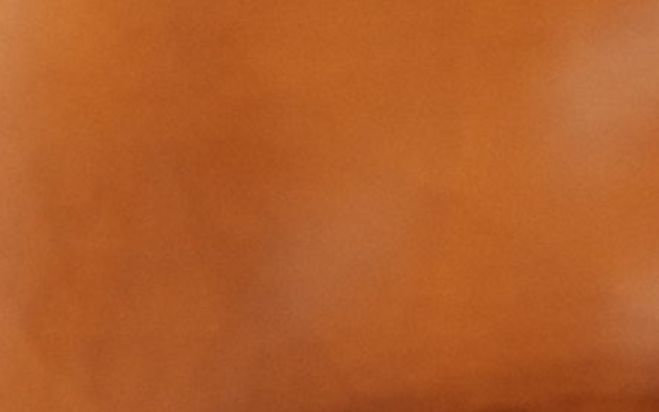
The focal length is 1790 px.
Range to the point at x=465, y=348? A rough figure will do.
approx. 3 centimetres
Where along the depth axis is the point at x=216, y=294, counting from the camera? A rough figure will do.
approx. 3 centimetres
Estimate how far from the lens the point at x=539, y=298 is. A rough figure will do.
approx. 3 centimetres
